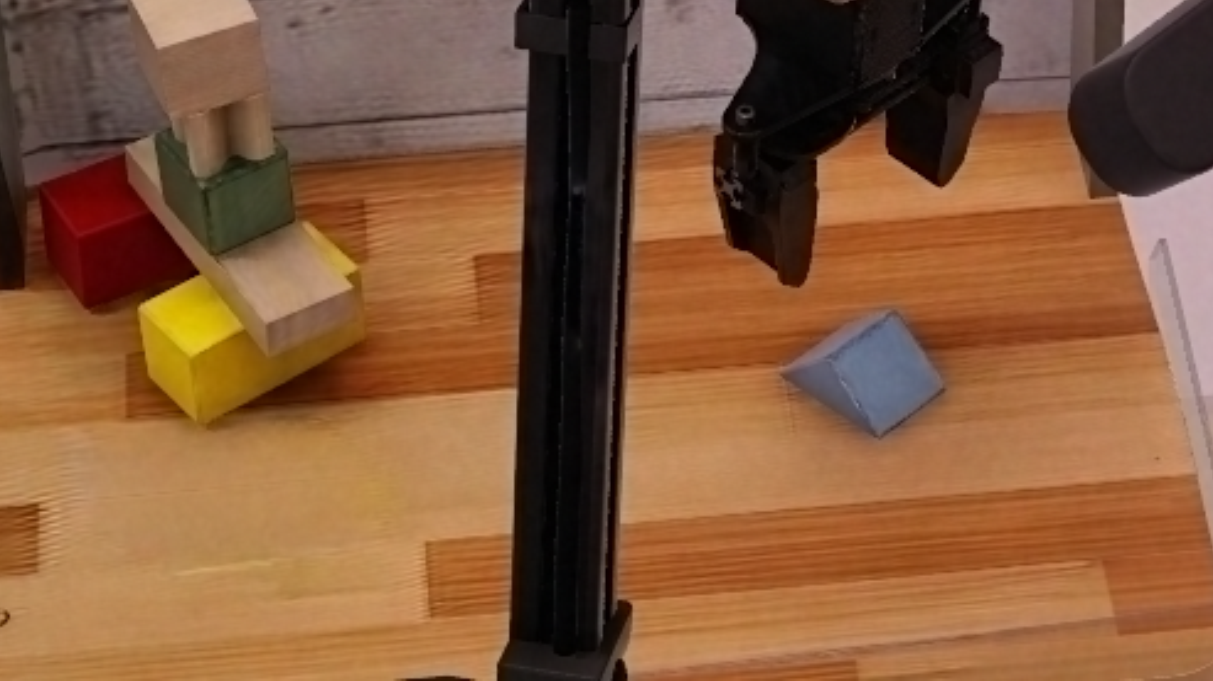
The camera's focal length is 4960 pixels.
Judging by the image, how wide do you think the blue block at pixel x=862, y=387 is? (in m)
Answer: 0.03 meters
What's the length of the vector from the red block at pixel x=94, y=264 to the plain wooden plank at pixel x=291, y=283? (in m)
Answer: 0.08 meters
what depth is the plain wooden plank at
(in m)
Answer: 1.42 meters
